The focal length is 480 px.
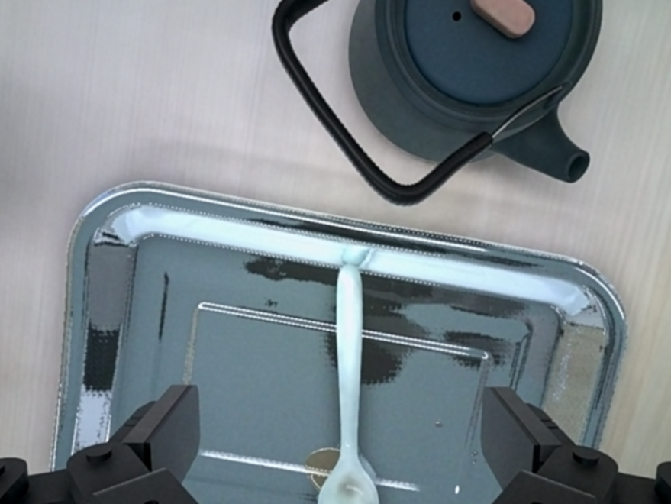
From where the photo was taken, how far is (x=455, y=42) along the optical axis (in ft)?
0.560

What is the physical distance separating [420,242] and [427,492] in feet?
0.438

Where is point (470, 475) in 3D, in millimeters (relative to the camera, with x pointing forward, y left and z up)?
(246, -70, -116)

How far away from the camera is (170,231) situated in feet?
0.749

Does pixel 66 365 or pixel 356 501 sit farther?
pixel 356 501

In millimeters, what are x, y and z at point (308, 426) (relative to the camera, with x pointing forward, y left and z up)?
(242, 14, -89)

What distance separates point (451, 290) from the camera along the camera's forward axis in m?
0.234

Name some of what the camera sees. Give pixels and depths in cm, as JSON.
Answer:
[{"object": "white spoon", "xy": [350, 492], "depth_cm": 24.5}, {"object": "dark teapot", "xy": [385, 55], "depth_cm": 17.2}]

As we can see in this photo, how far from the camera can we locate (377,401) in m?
0.240

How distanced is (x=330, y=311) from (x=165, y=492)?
16.0 cm

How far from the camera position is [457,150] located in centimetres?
16.2

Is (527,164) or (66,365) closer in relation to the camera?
(527,164)

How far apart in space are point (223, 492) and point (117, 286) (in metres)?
0.118

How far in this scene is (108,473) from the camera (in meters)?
0.093

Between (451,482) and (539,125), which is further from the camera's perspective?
(451,482)

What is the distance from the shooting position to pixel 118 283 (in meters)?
0.229

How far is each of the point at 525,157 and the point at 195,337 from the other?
0.561ft

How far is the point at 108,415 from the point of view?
239 mm
